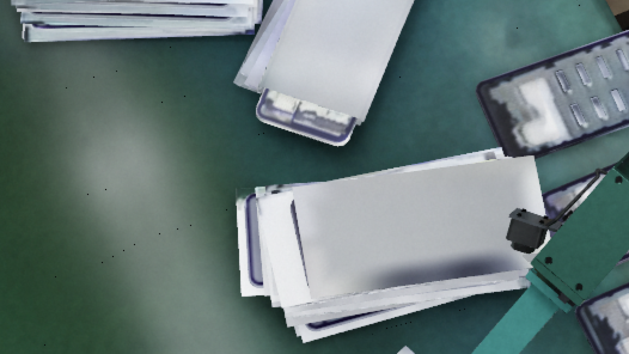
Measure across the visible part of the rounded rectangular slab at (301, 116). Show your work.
Physical span: about 7.7 cm
Edges: (258, 102), (351, 133)
Span in pixels = sqrt((351 - 258)^2 + (133 - 102)^2) = 98 px
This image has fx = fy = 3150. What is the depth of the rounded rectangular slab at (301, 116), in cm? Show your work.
Distance from the camera = focal length * physical span / span in pixels = 3150 * 7.7 / 98 = 247.5 cm
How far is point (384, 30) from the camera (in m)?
2.460
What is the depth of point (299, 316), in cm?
235.9
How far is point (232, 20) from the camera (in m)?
2.480
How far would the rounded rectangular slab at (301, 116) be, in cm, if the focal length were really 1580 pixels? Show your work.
Distance from the camera = focal length * physical span / span in pixels = 1580 * 7.7 / 98 = 124.1 cm
